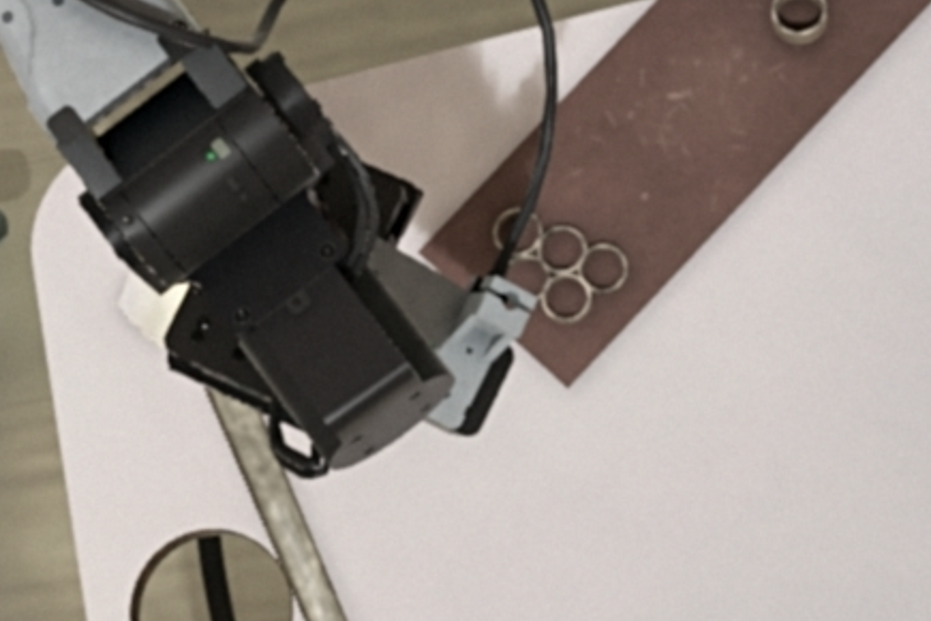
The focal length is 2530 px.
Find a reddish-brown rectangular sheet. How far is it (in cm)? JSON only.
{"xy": [664, 103], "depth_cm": 120.8}
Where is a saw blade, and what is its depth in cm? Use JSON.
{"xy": [292, 538], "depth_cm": 119.8}
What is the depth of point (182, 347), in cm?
103.2
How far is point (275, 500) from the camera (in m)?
1.205
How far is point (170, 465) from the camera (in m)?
1.222
